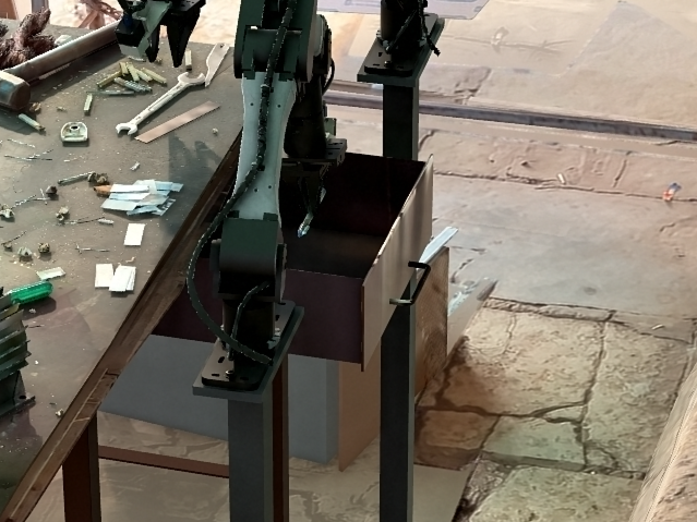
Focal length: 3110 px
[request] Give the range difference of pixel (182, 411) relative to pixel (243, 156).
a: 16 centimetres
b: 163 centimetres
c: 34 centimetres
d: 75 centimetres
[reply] b
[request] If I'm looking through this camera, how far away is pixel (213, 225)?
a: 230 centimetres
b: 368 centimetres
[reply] b
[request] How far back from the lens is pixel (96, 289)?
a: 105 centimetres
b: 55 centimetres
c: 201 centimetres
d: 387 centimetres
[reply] d
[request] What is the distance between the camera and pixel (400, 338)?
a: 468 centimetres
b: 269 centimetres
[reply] a
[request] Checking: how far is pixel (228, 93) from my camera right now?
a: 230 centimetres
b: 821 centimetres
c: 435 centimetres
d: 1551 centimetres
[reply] c
